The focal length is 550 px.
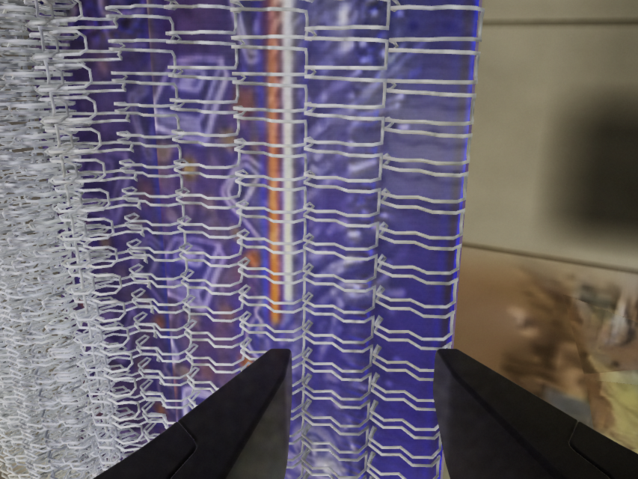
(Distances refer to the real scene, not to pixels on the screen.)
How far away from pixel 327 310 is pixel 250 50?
0.07 m

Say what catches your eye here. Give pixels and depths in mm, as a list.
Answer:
- white wire coil [407, 206]: 124 mm

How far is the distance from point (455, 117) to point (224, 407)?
3.13 inches

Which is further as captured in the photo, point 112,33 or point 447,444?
point 112,33

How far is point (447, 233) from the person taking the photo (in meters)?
0.13

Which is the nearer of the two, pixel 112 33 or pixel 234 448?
pixel 234 448

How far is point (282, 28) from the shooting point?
13.5 centimetres

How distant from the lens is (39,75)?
0.507 ft

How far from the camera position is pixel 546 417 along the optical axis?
2.94 inches

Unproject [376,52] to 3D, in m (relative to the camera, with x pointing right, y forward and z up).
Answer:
(0.013, 0.126, 0.043)

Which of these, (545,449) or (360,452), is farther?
(360,452)

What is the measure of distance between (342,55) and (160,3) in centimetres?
5.6

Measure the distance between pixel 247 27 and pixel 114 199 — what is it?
0.07 meters

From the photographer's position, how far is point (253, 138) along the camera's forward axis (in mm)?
147

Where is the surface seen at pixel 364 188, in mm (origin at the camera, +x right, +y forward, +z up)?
(11, 136, 13)

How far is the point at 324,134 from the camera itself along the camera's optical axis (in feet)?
0.45

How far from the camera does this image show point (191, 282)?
17.2 centimetres

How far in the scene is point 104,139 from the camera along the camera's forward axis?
173 mm
